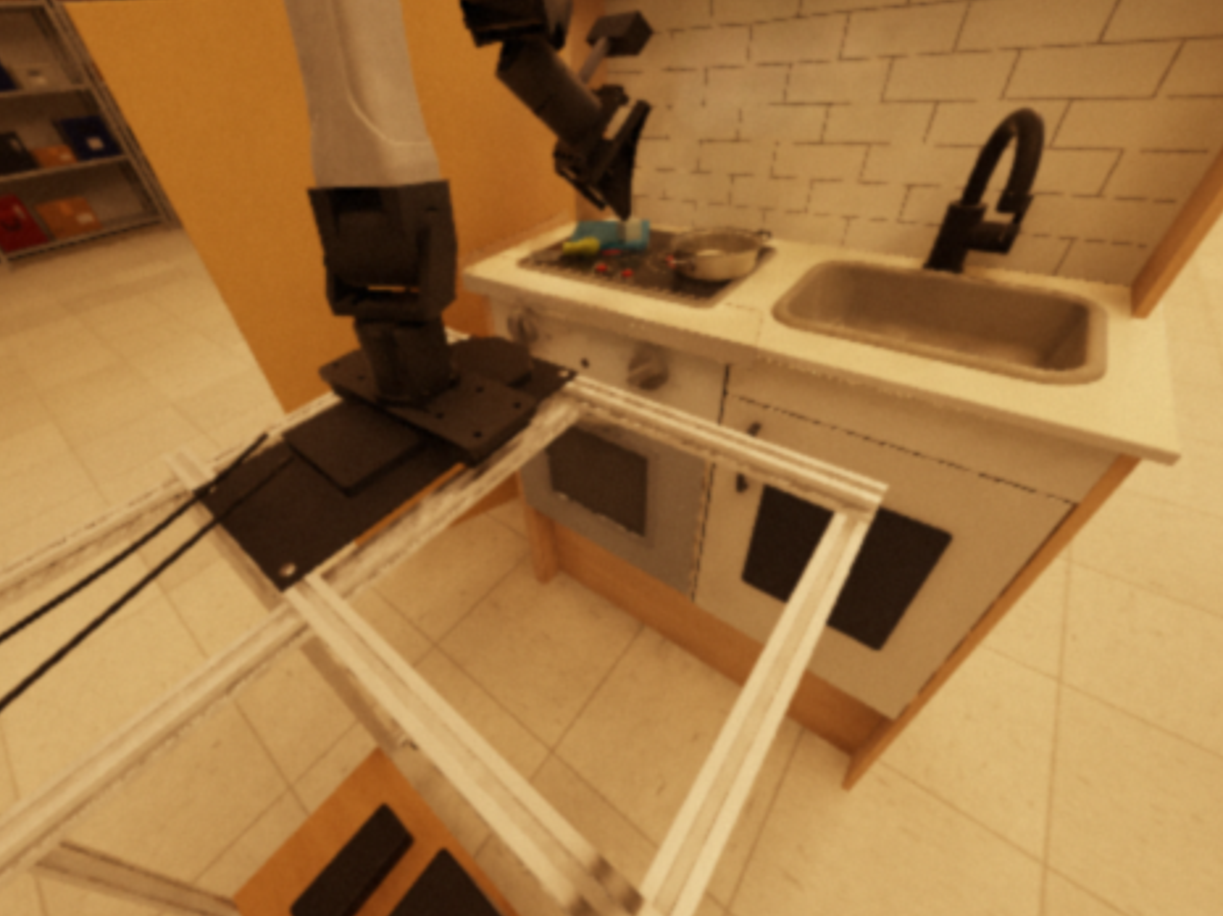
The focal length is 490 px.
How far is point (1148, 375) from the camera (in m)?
0.358
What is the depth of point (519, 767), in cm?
79.8
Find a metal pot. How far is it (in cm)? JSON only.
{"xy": [724, 261], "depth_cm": 52.4}
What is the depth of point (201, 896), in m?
0.574
